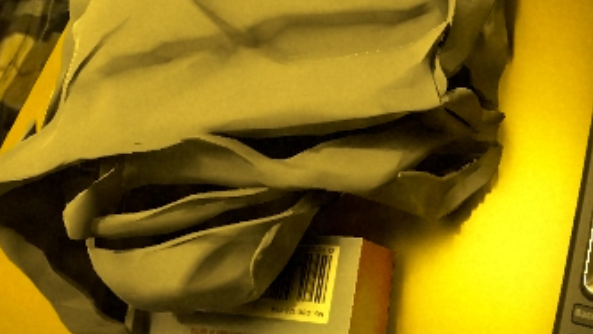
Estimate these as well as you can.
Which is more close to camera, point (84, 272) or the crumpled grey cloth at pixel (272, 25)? crumpled grey cloth at pixel (272, 25)
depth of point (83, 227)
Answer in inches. 7.8
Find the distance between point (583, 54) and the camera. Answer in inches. 8.0
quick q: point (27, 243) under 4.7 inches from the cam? No.
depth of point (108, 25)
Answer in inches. 8.3
